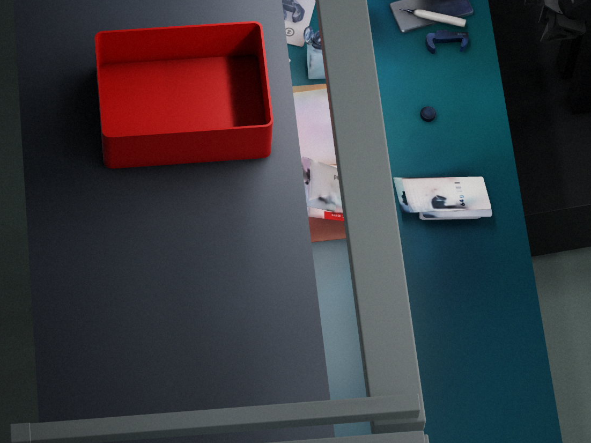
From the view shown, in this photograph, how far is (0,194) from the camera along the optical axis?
5724mm

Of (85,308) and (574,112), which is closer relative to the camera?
(85,308)

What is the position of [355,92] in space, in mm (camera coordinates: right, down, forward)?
(95, -205, 3960)

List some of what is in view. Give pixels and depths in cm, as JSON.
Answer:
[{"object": "red tote", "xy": [223, 100], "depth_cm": 449.8}, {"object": "white card pack", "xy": [418, 191], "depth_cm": 489.5}]

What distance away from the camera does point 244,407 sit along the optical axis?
365.9cm

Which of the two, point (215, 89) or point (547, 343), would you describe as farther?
point (547, 343)

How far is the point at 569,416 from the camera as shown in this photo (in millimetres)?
5517

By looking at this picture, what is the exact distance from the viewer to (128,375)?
423.6cm

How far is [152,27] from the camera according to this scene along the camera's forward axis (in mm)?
4572

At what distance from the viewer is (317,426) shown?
4.205 m

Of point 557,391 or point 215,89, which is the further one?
point 557,391

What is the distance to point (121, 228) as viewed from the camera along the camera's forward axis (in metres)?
4.369

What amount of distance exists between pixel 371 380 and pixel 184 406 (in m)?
0.581

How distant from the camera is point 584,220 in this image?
18.222 ft

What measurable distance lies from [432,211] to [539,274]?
0.889 m

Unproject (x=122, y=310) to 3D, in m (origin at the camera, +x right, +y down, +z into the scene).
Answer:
(-0.299, 0.154, 4.293)

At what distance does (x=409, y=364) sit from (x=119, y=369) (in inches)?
27.18

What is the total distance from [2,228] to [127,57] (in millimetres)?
1266
